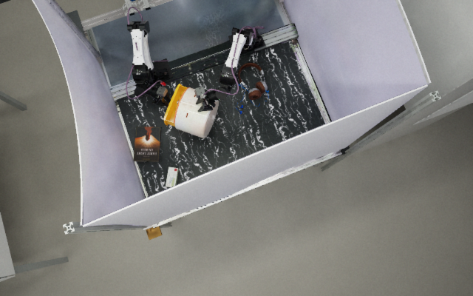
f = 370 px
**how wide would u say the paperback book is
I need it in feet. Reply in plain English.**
The paperback book measures 0.5 ft across.

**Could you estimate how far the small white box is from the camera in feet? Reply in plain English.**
The z-distance from the camera to the small white box is 6.8 ft.

